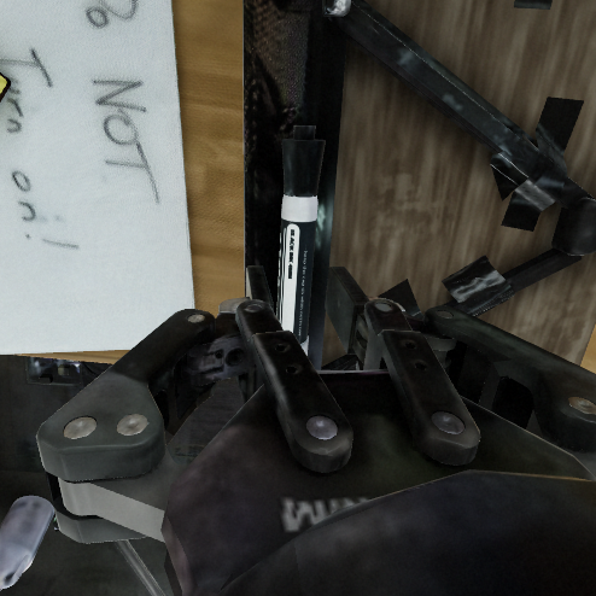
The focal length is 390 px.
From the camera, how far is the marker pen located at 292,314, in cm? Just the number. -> 19.5
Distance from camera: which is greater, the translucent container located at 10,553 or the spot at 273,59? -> translucent container located at 10,553
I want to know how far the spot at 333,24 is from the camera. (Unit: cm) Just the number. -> 15.5
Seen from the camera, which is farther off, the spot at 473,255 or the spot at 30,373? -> spot at 30,373
